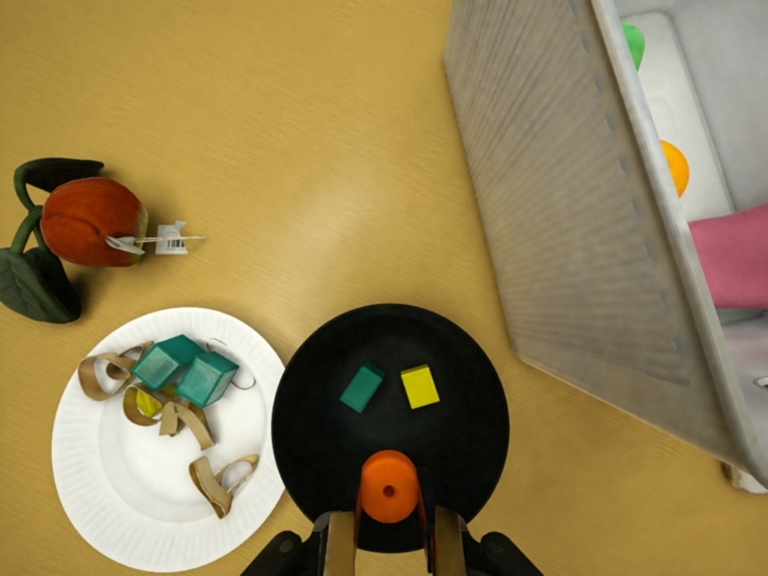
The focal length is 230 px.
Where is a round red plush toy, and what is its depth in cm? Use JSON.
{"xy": [115, 223], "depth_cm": 19.7}
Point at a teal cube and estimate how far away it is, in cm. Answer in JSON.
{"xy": [208, 387], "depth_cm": 21.0}
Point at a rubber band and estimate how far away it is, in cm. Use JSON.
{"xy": [214, 484], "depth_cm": 21.0}
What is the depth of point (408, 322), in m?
0.212
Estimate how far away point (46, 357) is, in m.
0.238
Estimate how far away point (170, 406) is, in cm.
20.9
